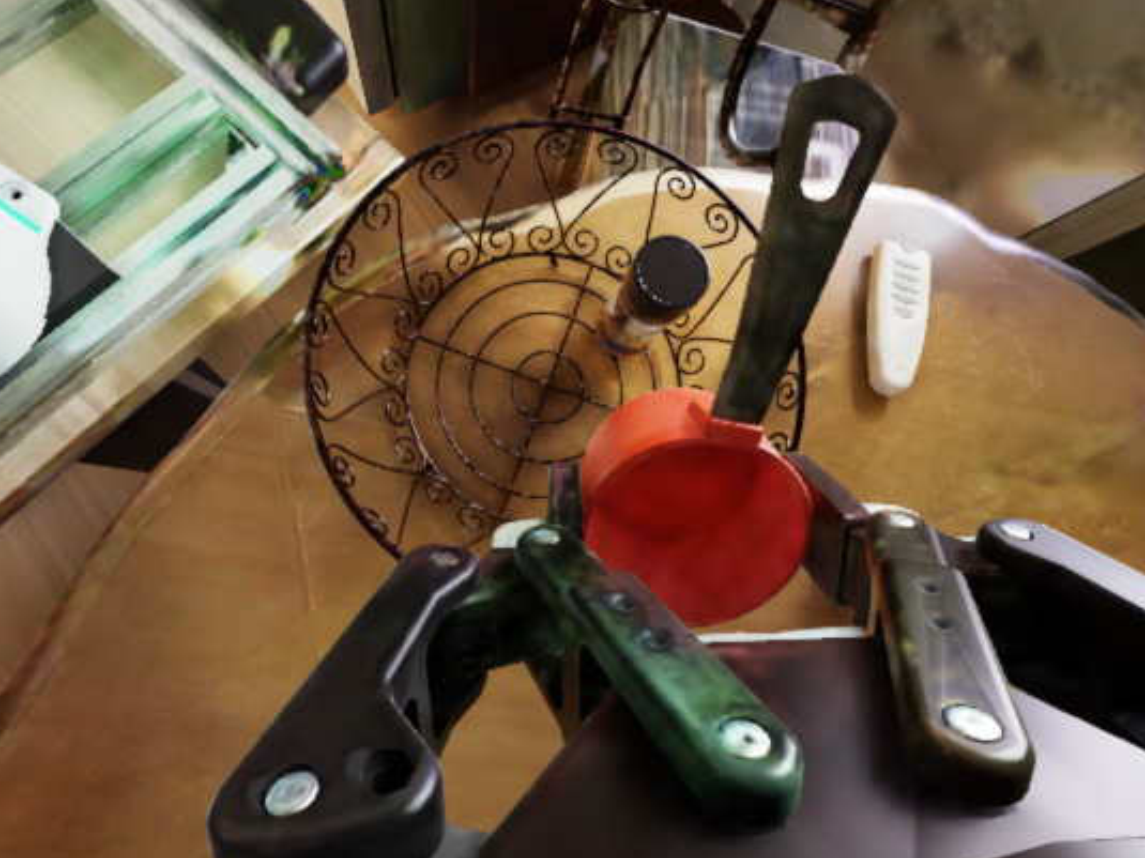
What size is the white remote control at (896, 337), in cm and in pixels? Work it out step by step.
Actual span ≈ 13.2 cm
Edge pixels: (893, 393), (901, 244)
Span in the image = √((901 − 893)² + (393 − 244)²) = 149 px
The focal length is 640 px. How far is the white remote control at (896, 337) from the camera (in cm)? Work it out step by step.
Depth = focal length × actual span / span in the image = 640 × 13.2 / 149 = 56.7 cm
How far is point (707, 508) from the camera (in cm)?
18.2
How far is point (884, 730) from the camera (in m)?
0.078
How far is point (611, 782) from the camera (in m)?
0.072
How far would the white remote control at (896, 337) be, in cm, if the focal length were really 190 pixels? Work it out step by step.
Depth = focal length × actual span / span in the image = 190 × 13.2 / 149 = 16.8 cm
